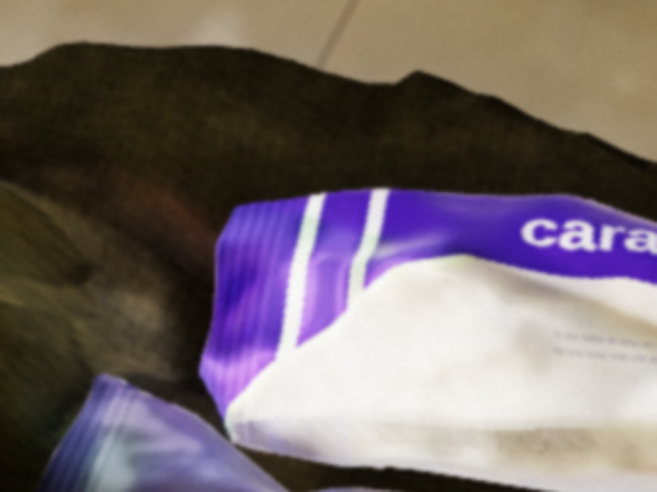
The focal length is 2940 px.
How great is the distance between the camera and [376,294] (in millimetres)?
778

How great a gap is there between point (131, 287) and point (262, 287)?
70mm

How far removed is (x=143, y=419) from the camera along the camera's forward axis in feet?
2.671

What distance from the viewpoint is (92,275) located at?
2.817 feet

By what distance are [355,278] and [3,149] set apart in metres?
0.145

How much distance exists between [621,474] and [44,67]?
9.05 inches

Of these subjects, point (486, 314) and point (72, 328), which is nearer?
point (486, 314)

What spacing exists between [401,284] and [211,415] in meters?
0.098

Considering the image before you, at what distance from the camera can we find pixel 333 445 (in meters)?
0.779

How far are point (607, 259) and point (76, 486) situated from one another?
0.158 meters

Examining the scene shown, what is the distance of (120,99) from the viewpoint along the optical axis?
87.3cm

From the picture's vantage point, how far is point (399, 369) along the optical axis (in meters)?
0.772

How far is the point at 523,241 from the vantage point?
80.2 centimetres

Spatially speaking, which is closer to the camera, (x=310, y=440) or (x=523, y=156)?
(x=310, y=440)

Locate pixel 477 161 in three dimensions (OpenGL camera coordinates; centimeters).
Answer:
(4.3, 2.5, -85.8)

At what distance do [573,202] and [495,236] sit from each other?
0.031m

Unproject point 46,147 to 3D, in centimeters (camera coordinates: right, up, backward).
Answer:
(-8.4, 2.9, -87.9)

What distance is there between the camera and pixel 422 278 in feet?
2.550

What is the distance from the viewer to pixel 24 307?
0.834 metres

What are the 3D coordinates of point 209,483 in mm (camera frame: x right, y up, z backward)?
(-32, -64, -795)
